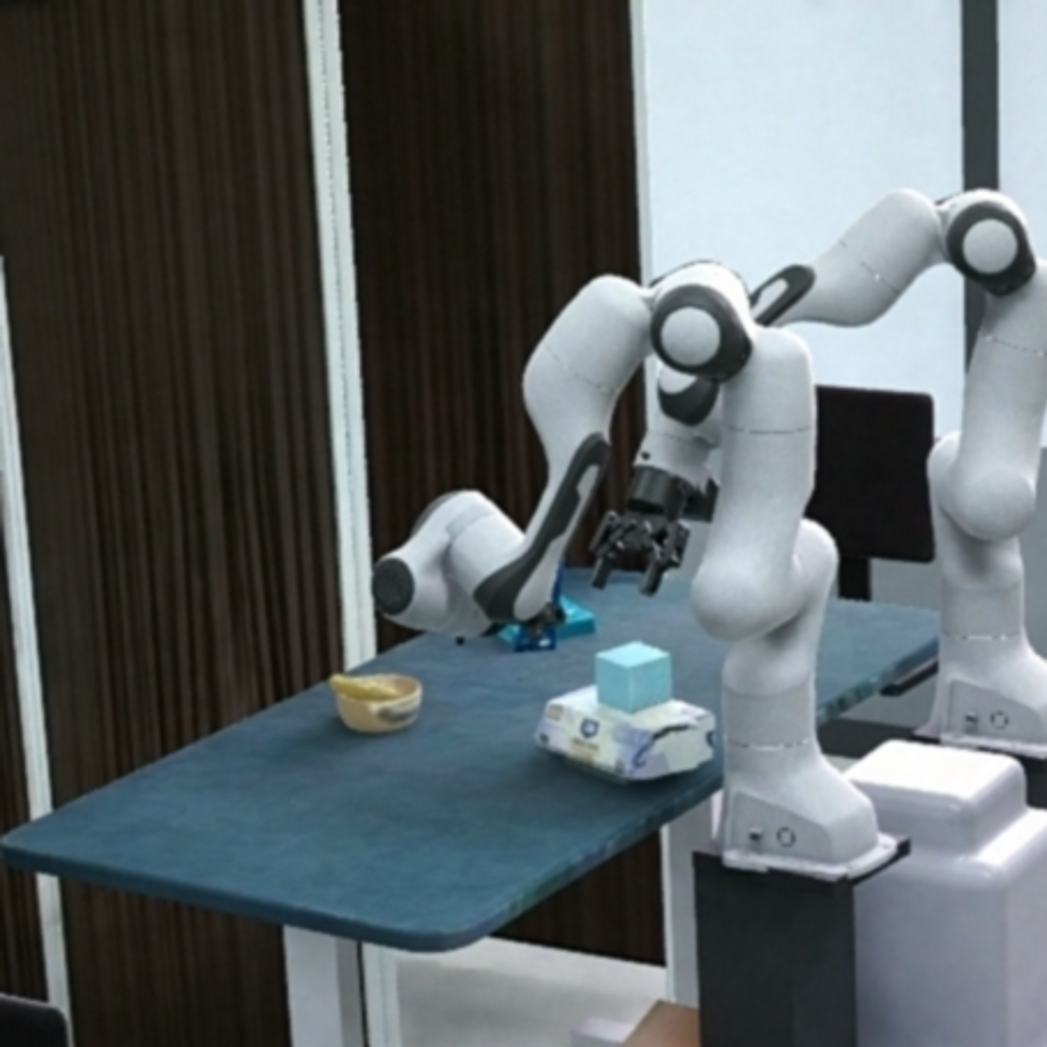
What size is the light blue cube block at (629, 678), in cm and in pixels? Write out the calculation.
True size ~ 10.0 cm
Edge pixels: (594, 678), (671, 678)
Apparent size = 671 - 594 = 77 px
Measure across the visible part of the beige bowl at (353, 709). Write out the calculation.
True size ~ 11.3 cm
Edge pixels: (336, 703), (419, 703)
Apparent size = 419 - 336 = 83 px
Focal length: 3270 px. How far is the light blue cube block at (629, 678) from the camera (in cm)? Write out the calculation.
Distance = focal length * true size / apparent size = 3270 * 10.0 / 77 = 424.7 cm
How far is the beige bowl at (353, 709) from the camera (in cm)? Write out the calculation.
Distance = focal length * true size / apparent size = 3270 * 11.3 / 83 = 445.2 cm
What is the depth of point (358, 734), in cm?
447.9
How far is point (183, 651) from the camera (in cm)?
475.1
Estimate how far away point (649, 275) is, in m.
5.053
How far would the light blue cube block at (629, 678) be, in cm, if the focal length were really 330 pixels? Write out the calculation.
Distance = focal length * true size / apparent size = 330 * 10.0 / 77 = 42.9 cm
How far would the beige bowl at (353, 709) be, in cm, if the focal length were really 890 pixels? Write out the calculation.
Distance = focal length * true size / apparent size = 890 * 11.3 / 83 = 121.2 cm
